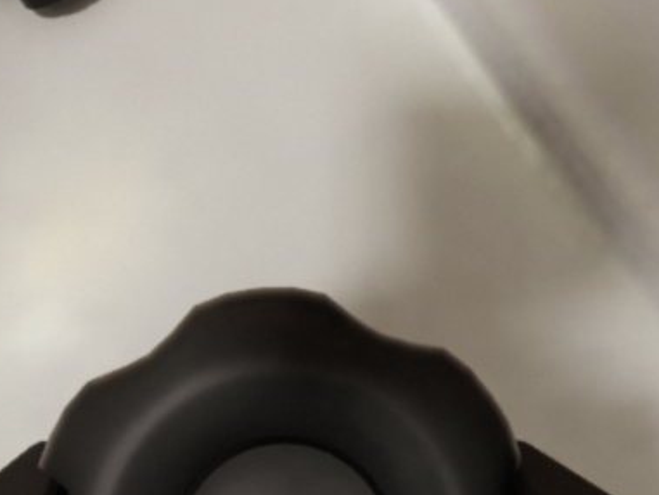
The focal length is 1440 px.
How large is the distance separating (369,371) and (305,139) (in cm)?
18.0

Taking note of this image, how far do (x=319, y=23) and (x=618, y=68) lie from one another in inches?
2.37

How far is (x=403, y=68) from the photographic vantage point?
0.907ft

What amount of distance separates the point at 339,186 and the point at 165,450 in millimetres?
180

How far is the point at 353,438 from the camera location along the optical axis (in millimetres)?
99

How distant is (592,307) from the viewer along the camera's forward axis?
10.87 inches

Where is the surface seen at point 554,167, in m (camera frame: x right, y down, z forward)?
(0.042, -0.015, 0.277)

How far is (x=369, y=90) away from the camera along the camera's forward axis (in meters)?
0.28

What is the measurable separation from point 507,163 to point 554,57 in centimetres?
2.4

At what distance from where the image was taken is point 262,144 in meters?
0.27

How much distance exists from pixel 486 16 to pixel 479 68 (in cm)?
1.0

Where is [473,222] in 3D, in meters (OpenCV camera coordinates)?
(0.027, -0.005, 0.276)

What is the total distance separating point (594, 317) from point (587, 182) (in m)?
0.03

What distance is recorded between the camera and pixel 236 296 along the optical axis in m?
0.10

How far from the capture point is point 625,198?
270mm

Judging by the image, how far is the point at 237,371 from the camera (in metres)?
0.10

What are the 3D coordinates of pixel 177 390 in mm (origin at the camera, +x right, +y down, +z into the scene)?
(-10, 10, 96)

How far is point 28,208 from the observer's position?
270 mm
